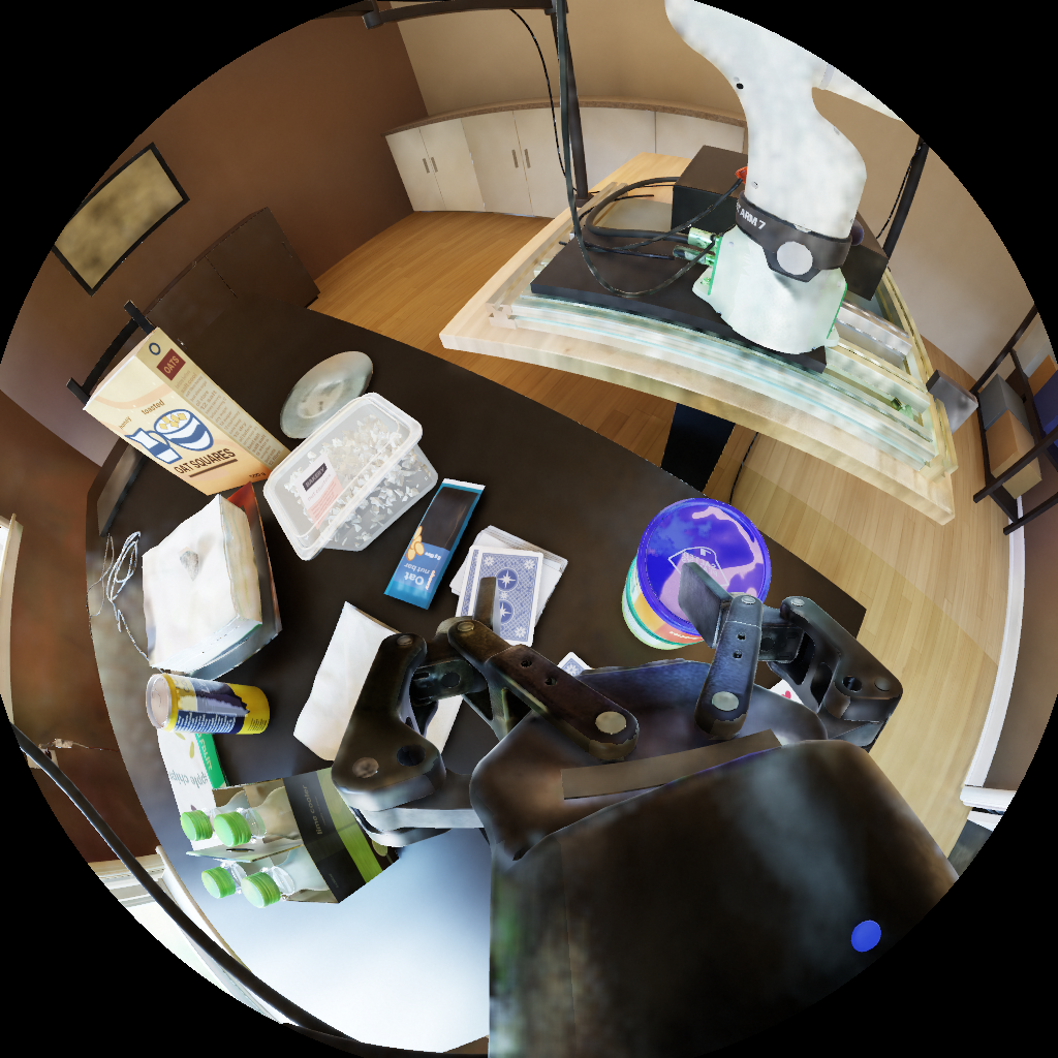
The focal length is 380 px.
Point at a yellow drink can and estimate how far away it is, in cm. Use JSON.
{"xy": [210, 709], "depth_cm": 25.0}
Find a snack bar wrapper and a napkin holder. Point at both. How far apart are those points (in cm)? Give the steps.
Snack bar wrapper: pixel (444, 514), depth ≈ 37.8 cm
Napkin holder: pixel (213, 667), depth ≈ 33.6 cm
Difference in the image plane ≈ 35.8 cm
Depth difference = 37.8 − 33.6 = 4.2 cm
Straight-line distance = √(difference in the image plane² + depth difference²) = √(35.8² + 4.2²) = 36.0 cm
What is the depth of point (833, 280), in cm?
23.0
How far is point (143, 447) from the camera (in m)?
0.343
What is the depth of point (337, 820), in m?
0.230
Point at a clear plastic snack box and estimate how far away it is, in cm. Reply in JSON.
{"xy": [335, 464], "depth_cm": 35.5}
